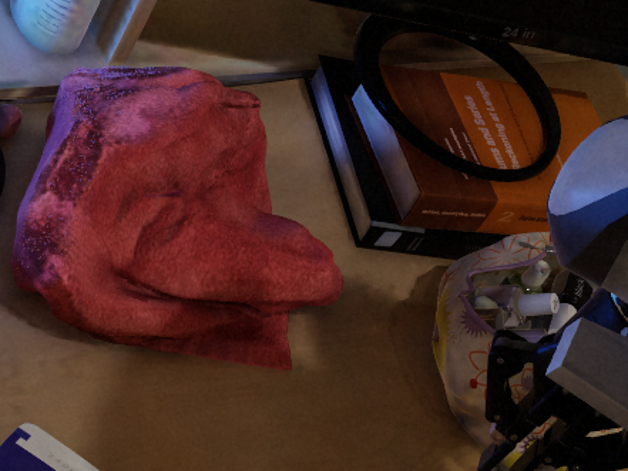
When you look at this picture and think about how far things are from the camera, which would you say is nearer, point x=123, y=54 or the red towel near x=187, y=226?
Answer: red towel near x=187, y=226
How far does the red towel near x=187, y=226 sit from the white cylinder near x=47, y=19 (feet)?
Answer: 0.8
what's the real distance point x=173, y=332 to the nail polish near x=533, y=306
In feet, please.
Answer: 1.0
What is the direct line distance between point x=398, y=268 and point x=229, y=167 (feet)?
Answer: 0.7
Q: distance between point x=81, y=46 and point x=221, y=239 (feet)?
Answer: 0.9
